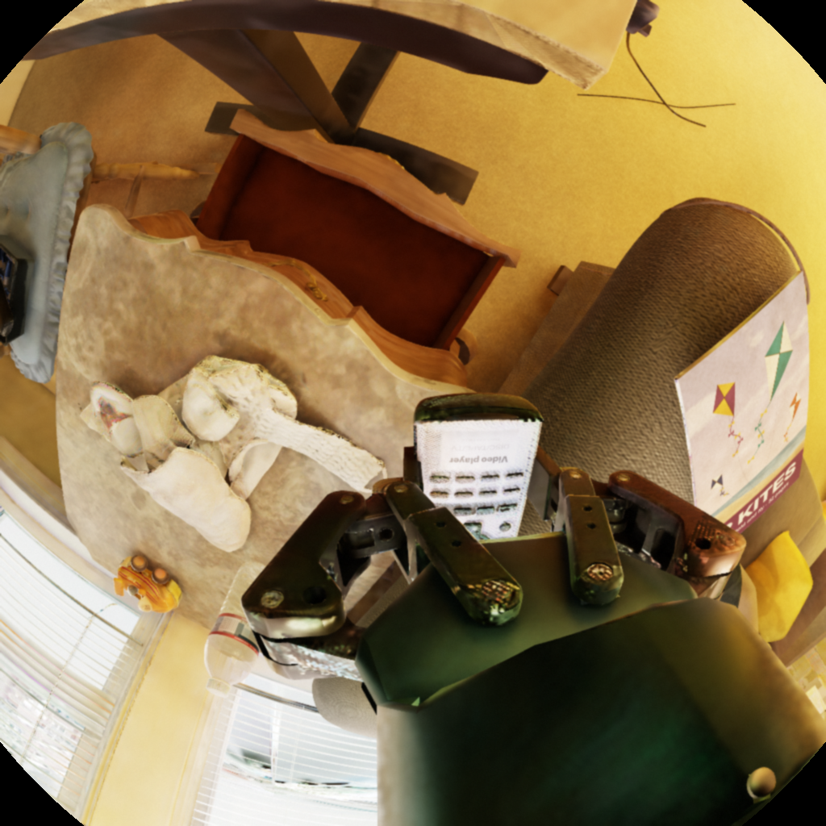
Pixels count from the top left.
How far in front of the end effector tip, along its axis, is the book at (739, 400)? Roughly 0.6 cm
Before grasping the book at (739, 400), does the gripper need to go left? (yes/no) No
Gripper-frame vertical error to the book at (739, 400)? Up 2.9 cm
